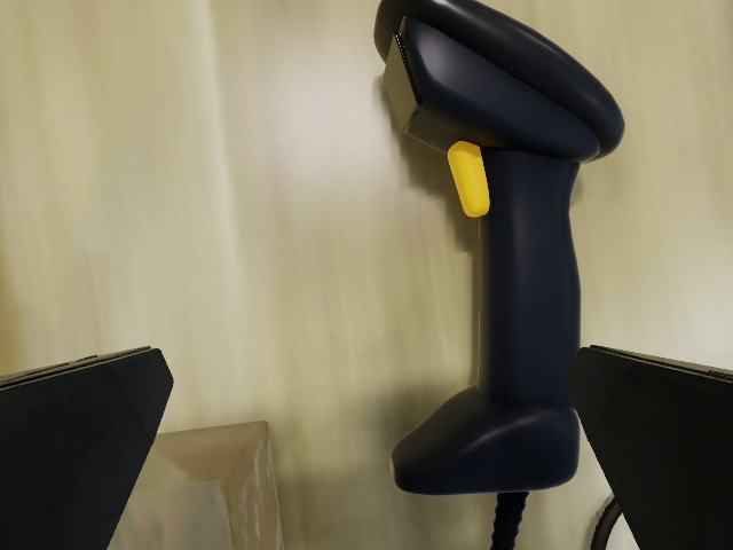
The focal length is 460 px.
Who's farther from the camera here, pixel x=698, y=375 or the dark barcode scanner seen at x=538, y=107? the dark barcode scanner seen at x=538, y=107
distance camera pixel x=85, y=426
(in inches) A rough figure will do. around 3 in
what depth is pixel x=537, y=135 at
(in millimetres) around 147 mm
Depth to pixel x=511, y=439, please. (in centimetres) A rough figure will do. around 15 cm
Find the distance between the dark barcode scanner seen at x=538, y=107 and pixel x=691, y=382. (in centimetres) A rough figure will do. around 11 cm
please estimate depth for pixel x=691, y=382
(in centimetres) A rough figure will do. around 6 cm
